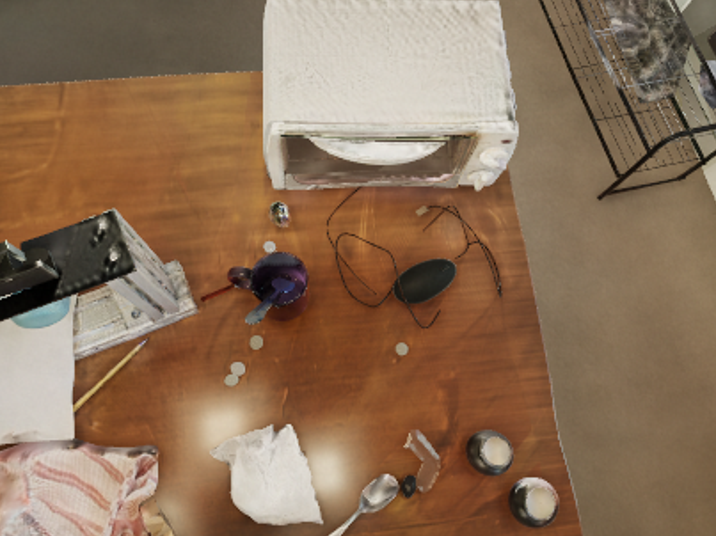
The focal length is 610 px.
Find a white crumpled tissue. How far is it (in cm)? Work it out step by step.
Position in the image: (258, 462)
Edge pixels: (250, 433), (281, 525)
Apparent size = sqrt((281 - 250)^2 + (525 - 433)^2) = 97 px
Real size: about 13.1 cm
Depth = focal length * real size / apparent size = 610 * 13.1 / 97 = 82.4 cm
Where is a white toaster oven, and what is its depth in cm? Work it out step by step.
Position in the image: (338, 55)
Edge pixels: (263, 92), (513, 94)
Apparent size = sqrt((513 - 263)^2 + (94 - 92)^2) = 250 px
Real size: about 34.9 cm
Depth = focal length * real size / apparent size = 610 * 34.9 / 250 = 85.2 cm
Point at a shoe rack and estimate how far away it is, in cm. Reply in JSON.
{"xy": [660, 70], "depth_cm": 172.8}
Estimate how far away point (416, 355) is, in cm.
94.4
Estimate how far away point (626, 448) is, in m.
1.704
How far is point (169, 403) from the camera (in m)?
0.892
